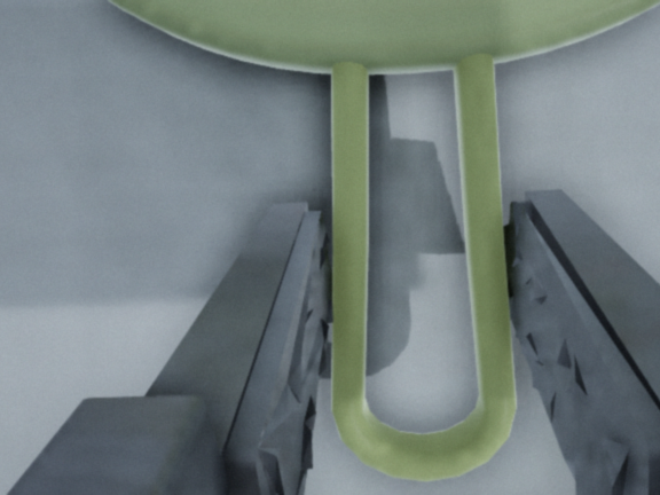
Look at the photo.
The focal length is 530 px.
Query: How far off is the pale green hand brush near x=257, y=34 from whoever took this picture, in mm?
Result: 59mm
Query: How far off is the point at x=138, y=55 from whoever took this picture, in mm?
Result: 83mm
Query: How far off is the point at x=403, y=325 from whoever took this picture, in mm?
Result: 85mm
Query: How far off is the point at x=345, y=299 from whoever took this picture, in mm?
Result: 64mm
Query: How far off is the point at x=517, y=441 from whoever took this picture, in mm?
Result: 86mm
